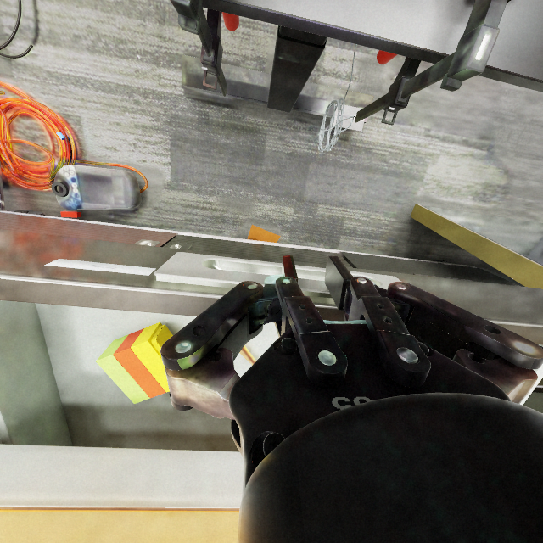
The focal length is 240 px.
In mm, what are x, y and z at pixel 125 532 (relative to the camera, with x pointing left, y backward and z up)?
(96, -157, -171)

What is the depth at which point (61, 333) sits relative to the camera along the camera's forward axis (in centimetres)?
25.3

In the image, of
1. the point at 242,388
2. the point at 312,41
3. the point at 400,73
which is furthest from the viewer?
the point at 312,41

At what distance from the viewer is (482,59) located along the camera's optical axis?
0.189 meters

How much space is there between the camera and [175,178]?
92.3 centimetres

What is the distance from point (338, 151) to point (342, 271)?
0.929m

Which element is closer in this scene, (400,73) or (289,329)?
(289,329)

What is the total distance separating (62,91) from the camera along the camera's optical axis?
0.803 meters

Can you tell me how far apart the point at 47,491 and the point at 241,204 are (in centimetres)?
91.1

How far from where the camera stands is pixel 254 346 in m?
0.273

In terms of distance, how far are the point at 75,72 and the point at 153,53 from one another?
0.267m

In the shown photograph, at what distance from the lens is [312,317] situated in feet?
0.299

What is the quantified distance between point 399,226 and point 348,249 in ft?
0.771

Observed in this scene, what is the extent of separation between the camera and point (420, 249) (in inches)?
42.97

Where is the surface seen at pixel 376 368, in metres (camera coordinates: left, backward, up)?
(-0.034, -0.078, -0.031)

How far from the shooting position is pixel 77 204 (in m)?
0.873

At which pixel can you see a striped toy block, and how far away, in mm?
(153, 388), 246 mm

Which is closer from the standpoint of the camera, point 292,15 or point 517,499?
point 517,499
